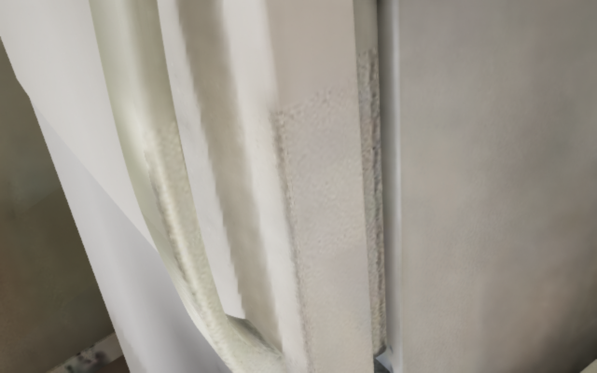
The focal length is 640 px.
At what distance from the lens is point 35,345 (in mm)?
1628

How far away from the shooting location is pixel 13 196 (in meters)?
1.428

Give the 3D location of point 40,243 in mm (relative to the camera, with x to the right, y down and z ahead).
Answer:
(-615, 137, 1519)

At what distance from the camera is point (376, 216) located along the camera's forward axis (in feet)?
1.189

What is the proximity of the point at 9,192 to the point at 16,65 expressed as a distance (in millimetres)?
681

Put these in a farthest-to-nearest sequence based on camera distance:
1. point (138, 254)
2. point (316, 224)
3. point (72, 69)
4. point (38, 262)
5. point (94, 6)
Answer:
point (38, 262) → point (138, 254) → point (72, 69) → point (316, 224) → point (94, 6)

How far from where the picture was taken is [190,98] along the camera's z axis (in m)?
0.334

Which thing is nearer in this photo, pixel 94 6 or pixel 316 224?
pixel 94 6

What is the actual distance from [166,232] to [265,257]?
0.065 m

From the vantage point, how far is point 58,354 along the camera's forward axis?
1.685 metres

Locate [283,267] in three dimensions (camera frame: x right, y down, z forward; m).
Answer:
(-0.008, 0.042, 0.332)

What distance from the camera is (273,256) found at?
336mm

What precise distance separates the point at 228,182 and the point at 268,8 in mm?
120

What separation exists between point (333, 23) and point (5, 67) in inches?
47.99

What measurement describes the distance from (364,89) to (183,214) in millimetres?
106

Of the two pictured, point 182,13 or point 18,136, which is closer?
point 182,13

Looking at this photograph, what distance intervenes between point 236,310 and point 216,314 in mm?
91

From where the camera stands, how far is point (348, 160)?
308 millimetres

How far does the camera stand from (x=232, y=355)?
1.183ft

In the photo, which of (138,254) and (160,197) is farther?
(138,254)

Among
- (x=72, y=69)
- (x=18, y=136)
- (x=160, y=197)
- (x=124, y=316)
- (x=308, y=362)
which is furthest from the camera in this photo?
(x=18, y=136)

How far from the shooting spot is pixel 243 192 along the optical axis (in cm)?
33.1

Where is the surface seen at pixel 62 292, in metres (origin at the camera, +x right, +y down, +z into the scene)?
(-0.597, 0.268, 1.615)
